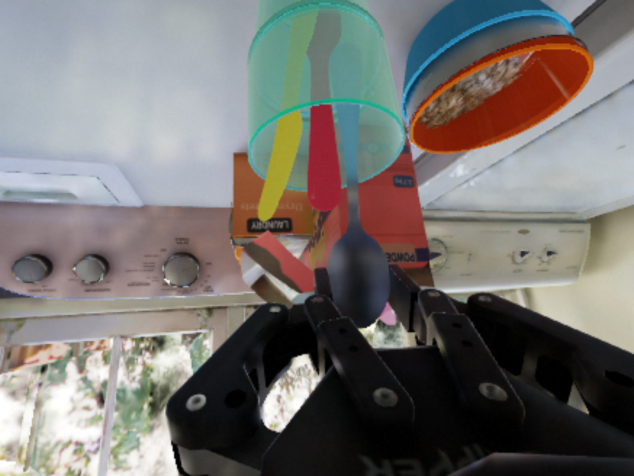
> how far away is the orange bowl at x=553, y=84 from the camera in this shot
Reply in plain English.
About 9.3 inches from the camera.
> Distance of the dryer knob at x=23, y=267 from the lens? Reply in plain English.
17.6 inches, roughly.
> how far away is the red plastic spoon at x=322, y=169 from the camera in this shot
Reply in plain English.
Depth: 7.4 inches.
